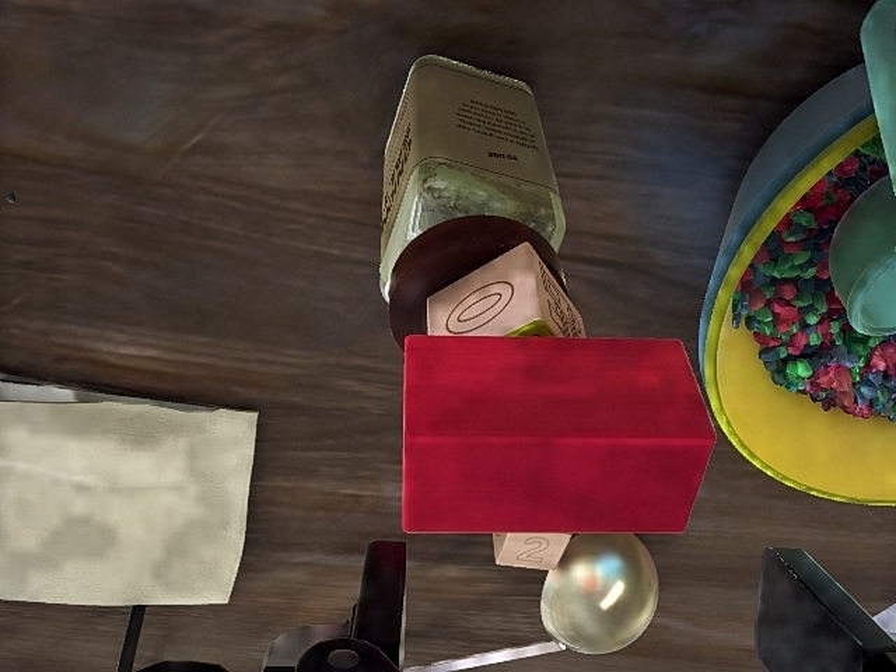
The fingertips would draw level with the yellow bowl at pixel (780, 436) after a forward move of 147 millimeters.
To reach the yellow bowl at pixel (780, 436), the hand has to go right.
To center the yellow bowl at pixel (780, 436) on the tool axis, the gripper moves 101 millimeters to the right and 15 millimeters down.
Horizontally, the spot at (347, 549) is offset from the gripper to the left.
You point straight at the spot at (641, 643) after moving 101 millimeters to the right and 190 millimeters down.
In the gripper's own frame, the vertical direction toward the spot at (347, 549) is down.
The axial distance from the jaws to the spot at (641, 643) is 320 millimeters.
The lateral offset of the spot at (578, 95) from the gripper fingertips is 26 millimeters to the right.
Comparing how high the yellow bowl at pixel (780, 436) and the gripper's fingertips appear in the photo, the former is higher.
